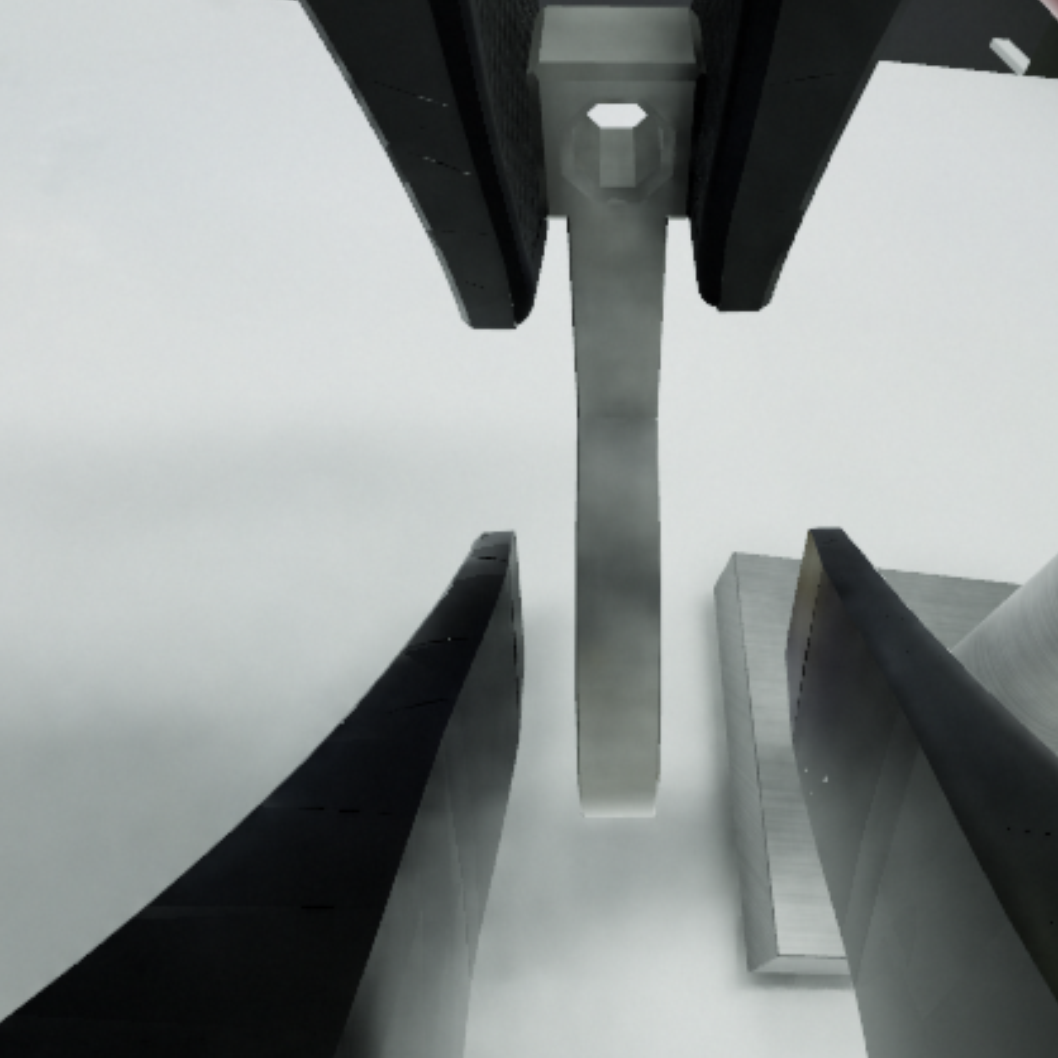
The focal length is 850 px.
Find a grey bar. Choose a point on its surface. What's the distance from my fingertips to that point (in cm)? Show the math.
Where the fingertips would meet: pixel (658, 596), depth ≈ 9.7 cm
Grey bar: pixel (621, 580), depth ≈ 8.8 cm
Ahead = object depth − fingertip depth = 8.8 − 9.7 = -0.9 cm
Right of the fingertips ≈ -0.4 cm
Down from the fingertips ≈ -0.3 cm
Straight-line distance = √(ahead² + right² + down²) = √((-0.9)² + (-0.4)² + (-0.3)²) = 1.0 cm
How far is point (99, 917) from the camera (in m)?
0.144
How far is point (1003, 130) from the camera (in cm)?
42.5
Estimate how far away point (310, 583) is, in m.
0.191
